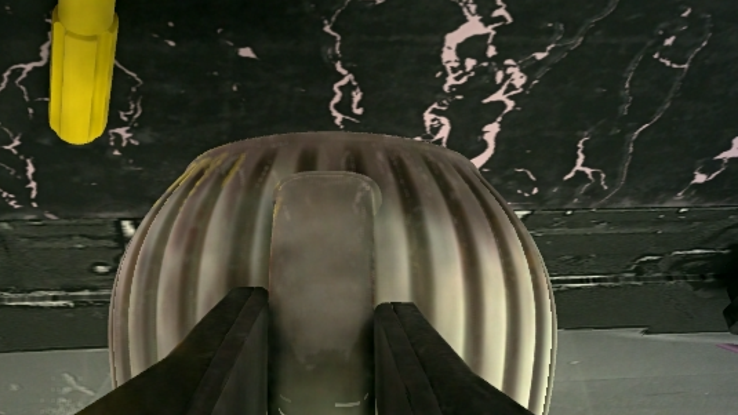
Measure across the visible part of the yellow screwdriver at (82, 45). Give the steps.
True span ≈ 1.9 cm
Endpoints: (51, 45), (115, 47)
Span in the image = √((115 − 51)² + (47 − 45)²) = 64 px
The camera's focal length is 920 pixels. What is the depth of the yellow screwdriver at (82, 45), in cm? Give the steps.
Depth = focal length × true span / span in the image = 920 × 1.9 / 64 = 27.3 cm
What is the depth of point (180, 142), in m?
0.346
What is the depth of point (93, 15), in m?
0.266
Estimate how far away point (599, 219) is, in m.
0.423
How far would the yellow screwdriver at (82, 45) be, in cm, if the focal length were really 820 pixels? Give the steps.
Depth = focal length × true span / span in the image = 820 × 1.9 / 64 = 24.3 cm
